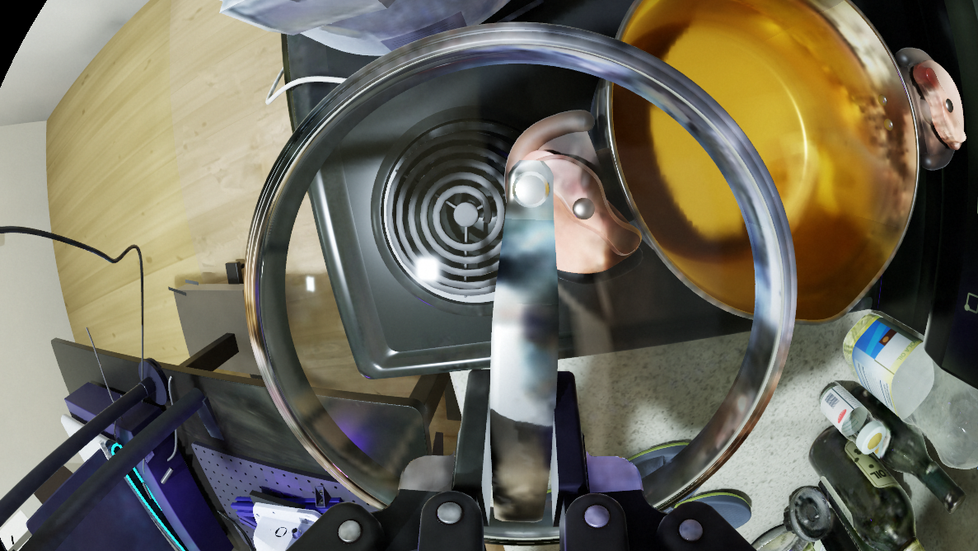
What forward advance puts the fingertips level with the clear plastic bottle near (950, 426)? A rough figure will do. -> 0.03 m
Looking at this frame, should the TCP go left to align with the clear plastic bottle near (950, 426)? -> No
